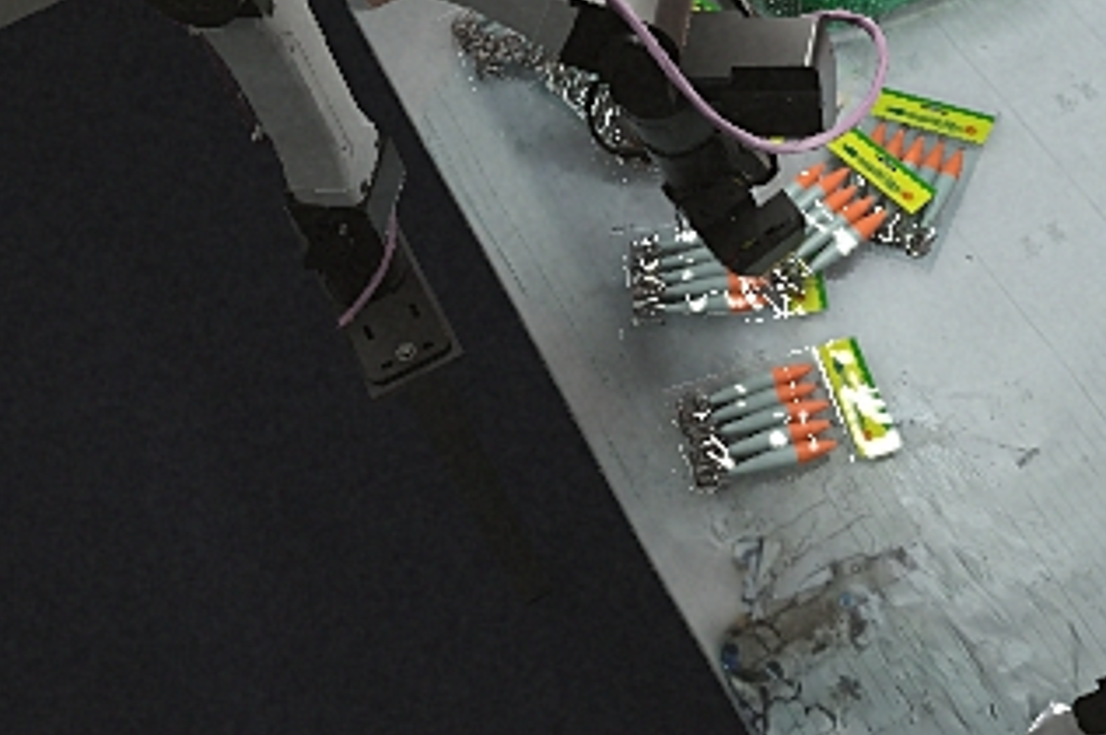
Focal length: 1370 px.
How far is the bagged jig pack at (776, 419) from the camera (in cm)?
101.8
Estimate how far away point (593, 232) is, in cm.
113.1
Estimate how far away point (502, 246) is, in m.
1.139
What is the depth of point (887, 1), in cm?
119.6
